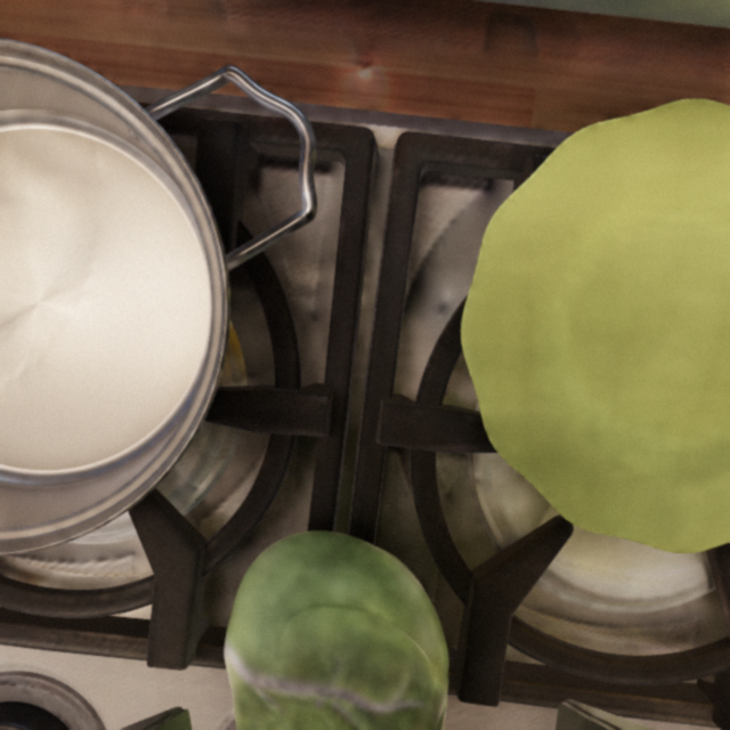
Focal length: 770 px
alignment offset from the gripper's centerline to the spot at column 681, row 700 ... right 8cm / down 3cm
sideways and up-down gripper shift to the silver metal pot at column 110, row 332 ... left 6cm / up 6cm
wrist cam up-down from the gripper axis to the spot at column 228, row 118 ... up 10cm
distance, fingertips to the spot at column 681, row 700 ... 9cm
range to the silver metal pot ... 18cm
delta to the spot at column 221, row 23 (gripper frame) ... left 4cm / up 12cm / forward 11cm
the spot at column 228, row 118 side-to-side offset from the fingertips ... left 3cm
